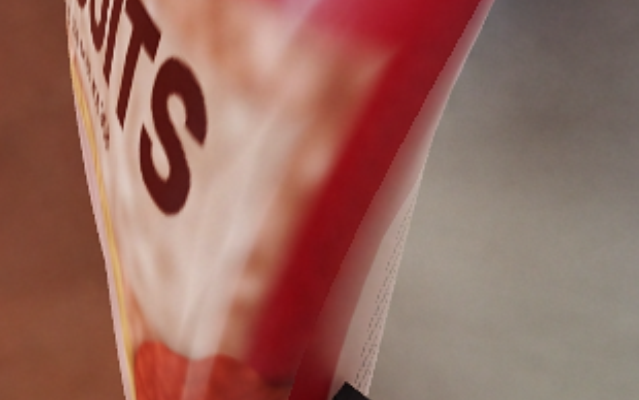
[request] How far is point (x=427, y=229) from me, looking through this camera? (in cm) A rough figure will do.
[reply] 33
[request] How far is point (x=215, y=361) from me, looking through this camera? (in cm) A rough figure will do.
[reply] 8
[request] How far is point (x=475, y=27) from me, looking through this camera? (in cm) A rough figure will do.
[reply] 7
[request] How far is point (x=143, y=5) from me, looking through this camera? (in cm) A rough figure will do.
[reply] 8
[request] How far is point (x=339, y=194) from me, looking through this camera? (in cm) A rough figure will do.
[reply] 7
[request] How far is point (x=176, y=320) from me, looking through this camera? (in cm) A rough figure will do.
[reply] 8
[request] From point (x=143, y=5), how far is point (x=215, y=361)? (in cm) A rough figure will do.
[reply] 5
